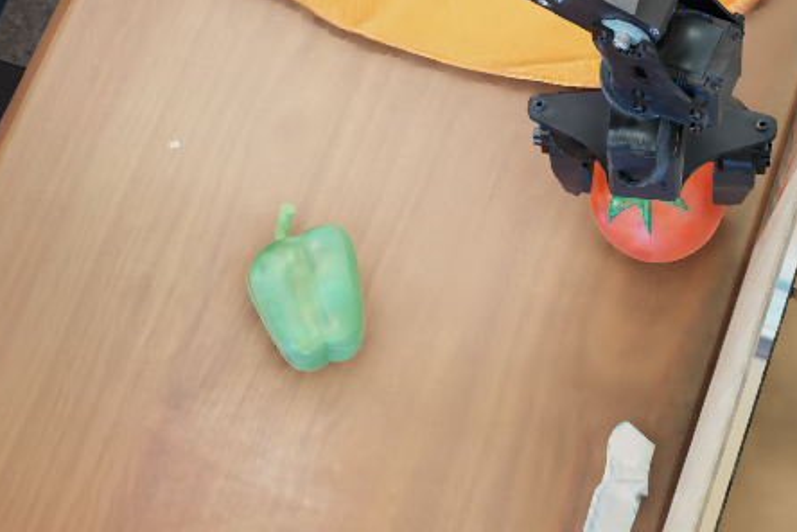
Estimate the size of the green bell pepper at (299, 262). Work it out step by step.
Real size: about 7.2 cm
Opposite edges: (285, 203), (325, 364)
Size in the image = sqrt((325 - 285)^2 + (364 - 203)^2) = 166 px
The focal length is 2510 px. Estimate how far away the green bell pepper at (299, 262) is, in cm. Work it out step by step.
Depth = focal length * real size / size in the image = 2510 * 7.2 / 166 = 108.9 cm
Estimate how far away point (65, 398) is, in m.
1.08
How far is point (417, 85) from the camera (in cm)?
114.9
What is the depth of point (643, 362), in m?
1.09
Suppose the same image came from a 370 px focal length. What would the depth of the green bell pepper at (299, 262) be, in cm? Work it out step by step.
Depth = focal length * real size / size in the image = 370 * 7.2 / 166 = 16.0 cm
